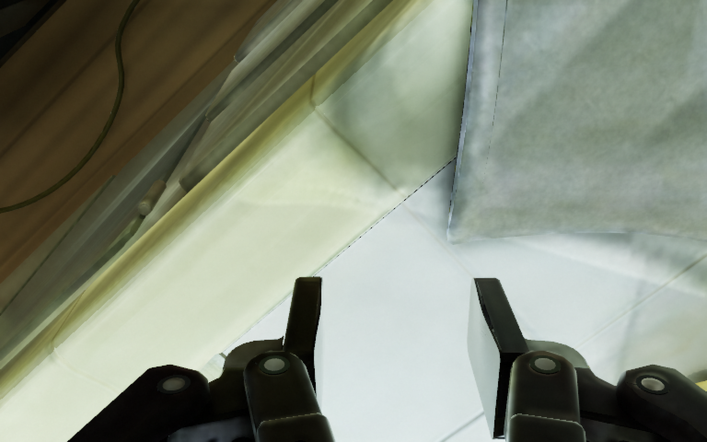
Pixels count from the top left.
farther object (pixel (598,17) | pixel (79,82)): Pixel (79,82)
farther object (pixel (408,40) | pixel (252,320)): Pixel (252,320)
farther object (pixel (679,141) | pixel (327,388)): Pixel (327,388)
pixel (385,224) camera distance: 305mm
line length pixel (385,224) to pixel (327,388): 87mm
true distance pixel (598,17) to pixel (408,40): 67mm
